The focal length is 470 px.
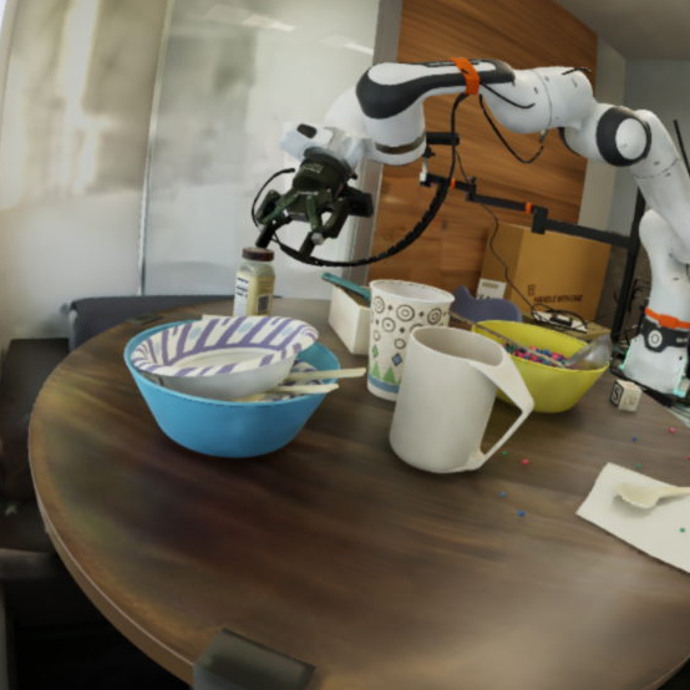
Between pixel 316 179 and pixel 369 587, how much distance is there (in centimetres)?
57.6

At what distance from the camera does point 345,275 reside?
2.223 meters

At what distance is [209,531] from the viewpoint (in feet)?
0.890

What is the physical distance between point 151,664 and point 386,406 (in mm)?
1132

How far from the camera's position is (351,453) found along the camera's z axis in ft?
1.271

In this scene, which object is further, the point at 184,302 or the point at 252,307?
the point at 184,302

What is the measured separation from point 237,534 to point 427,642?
0.131 m

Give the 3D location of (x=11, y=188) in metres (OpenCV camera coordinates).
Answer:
(-1.185, -0.545, 1.328)

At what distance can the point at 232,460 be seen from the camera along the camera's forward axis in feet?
1.147

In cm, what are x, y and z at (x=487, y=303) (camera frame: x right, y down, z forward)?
(71.3, -19.8, 228.7)

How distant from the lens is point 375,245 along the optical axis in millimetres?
2265

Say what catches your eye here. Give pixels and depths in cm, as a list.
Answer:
- pitcher [440,360]: 34.1 cm
- metal ladle [598,351]: 47.4 cm
- napkin [666,537]: 29.9 cm
- patterned bowl [186,360]: 40.5 cm
- blue bowl [211,422]: 31.0 cm
- spice jar [247,302]: 64.7 cm

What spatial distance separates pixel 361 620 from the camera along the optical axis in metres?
0.225

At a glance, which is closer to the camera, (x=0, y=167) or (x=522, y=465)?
(x=522, y=465)

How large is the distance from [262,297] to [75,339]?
1.110 metres

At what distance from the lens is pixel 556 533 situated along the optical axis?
31.1 centimetres

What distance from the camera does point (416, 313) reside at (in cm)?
45.3

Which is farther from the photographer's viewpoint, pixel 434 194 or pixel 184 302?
pixel 434 194
